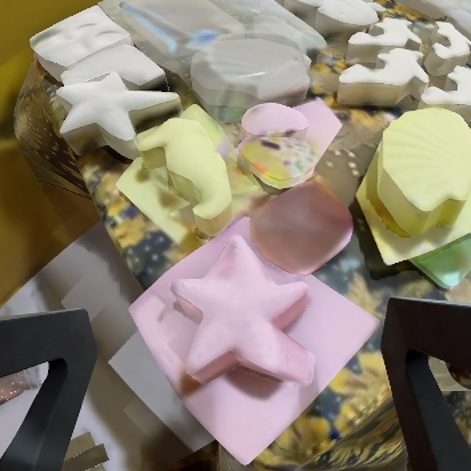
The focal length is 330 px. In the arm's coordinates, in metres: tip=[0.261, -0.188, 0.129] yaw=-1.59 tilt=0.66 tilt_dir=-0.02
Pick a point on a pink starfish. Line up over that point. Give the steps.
Pink starfish: at (266, 316)
Spot straight below the gripper: (242, 346)
Offset right in the picture ≈ 0.009 m
Offset up in the picture ≈ 0.011 m
Picture right, in the arm's axes = (cos(yaw), sin(yaw)) = (cos(-1.59), sin(-1.59)) = (-0.019, -1.000)
Picture up, in the arm's axes = (-sin(yaw), cos(yaw)) = (1.000, -0.019)
Move = offset right × picture right + offset up × picture up = 0.009 × (-0.019, -1.000) + 0.011 × (1.000, -0.019) = (0.011, -0.009) m
Target = tip + move = (0.261, -0.188) + (0.011, -0.009) = (0.272, -0.197) m
Length of the move = √(0.011² + (-0.009)²) = 0.014 m
Lined up before moving (within 0.02 m)? 0.014 < 0.02, so yes
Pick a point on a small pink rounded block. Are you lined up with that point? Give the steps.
Small pink rounded block: at (268, 135)
Spot straight below the gripper: (242, 346)
Offset right in the picture ≈ 0.010 m
Offset up in the picture ≈ 0.101 m
Picture right, in the arm's axes = (cos(yaw), sin(yaw)) = (cos(-1.59), sin(-1.59)) = (-0.019, -1.000)
Picture up, in the arm's axes = (-sin(yaw), cos(yaw)) = (1.000, -0.019)
Move = offset right × picture right + offset up × picture up = 0.010 × (-0.019, -1.000) + 0.101 × (1.000, -0.019) = (0.101, -0.012) m
Target = tip + move = (0.261, -0.188) + (0.101, -0.012) = (0.362, -0.200) m
Length of the move = √(0.101² + (-0.012)²) = 0.102 m
Lined up (within 0.02 m)? 0.102 ≥ 0.02, so no
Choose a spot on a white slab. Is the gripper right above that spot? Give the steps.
White slab: at (76, 30)
Spot straight below the gripper: (242, 346)
Offset right in the picture ≈ -0.133 m
Offset up in the picture ≈ 0.220 m
Picture right, in the arm's axes = (cos(yaw), sin(yaw)) = (cos(-1.59), sin(-1.59)) = (-0.019, -1.000)
Picture up, in the arm's axes = (-sin(yaw), cos(yaw)) = (1.000, -0.019)
Move = offset right × picture right + offset up × picture up = -0.133 × (-0.019, -1.000) + 0.220 × (1.000, -0.019) = (0.223, 0.129) m
Target = tip + move = (0.261, -0.188) + (0.223, 0.129) = (0.484, -0.059) m
Length of the move = √(0.223² + 0.129²) = 0.258 m
Lined up (within 0.02 m)? 0.258 ≥ 0.02, so no
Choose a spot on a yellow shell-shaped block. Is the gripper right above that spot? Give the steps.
Yellow shell-shaped block: at (434, 163)
Spot straight below the gripper: (242, 346)
Offset right in the picture ≈ 0.080 m
Offset up in the picture ≈ 0.072 m
Picture right, in the arm's axes = (cos(yaw), sin(yaw)) = (cos(-1.59), sin(-1.59)) = (-0.019, -1.000)
Picture up, in the arm's axes = (-sin(yaw), cos(yaw)) = (1.000, -0.019)
Move = offset right × picture right + offset up × picture up = 0.080 × (-0.019, -1.000) + 0.072 × (1.000, -0.019) = (0.070, -0.081) m
Target = tip + move = (0.261, -0.188) + (0.070, -0.081) = (0.331, -0.269) m
Length of the move = √(0.070² + (-0.081)²) = 0.107 m
Lined up (within 0.02 m)? 0.107 ≥ 0.02, so no
